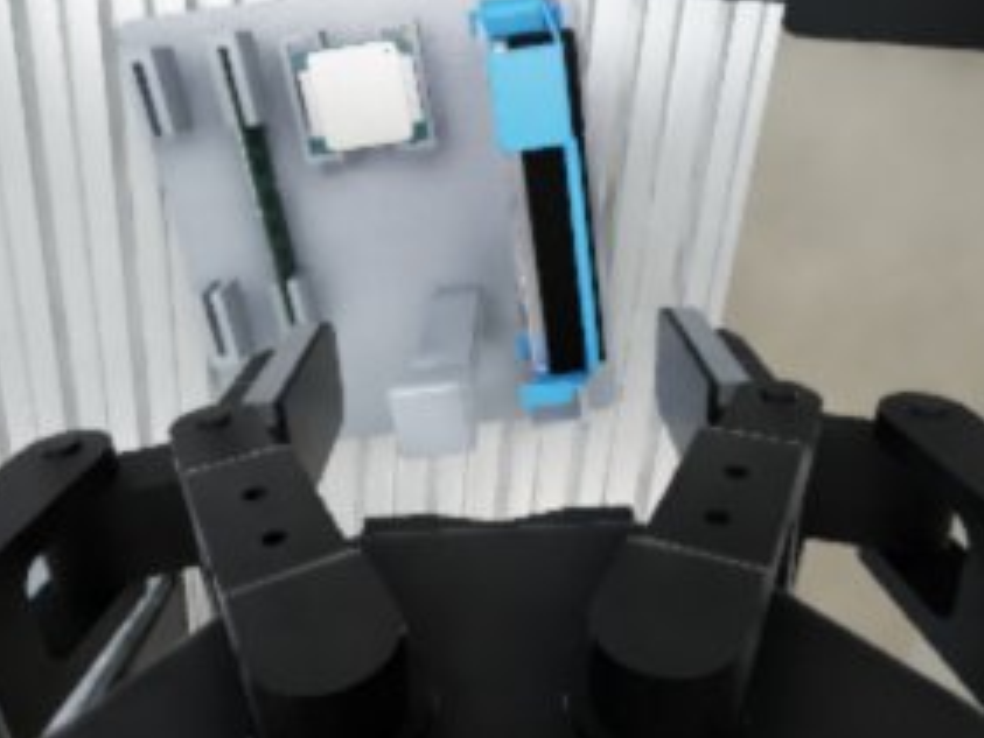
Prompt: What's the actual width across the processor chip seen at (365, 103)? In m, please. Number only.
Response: 0.05

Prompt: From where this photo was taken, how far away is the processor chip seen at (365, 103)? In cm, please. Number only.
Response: 35

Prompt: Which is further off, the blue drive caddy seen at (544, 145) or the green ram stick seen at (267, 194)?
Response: green ram stick

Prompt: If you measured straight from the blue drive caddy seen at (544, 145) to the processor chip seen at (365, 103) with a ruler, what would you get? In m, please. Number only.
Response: 0.16

